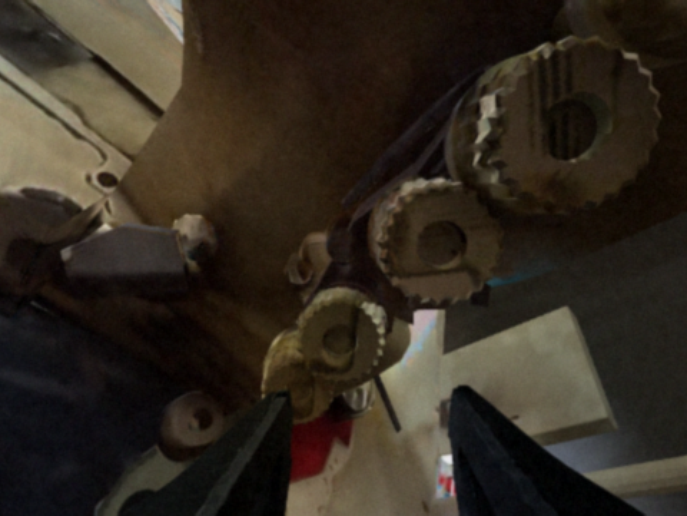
Q: depth of the point at (x=66, y=85)
A: 0.191 m
Q: Is the point at (x=95, y=209) out past 0.07 m from the camera? True or false?
A: True
Q: Which object has the greater depth, the point at (x=284, y=419) or the point at (x=566, y=232)?
A: The point at (x=566, y=232)
Q: What's the distance to the tan sewing machine knob located at (x=341, y=317) from the camera position?
A: 0.107 m
Q: what depth is the point at (x=15, y=303) at
A: 0.211 m
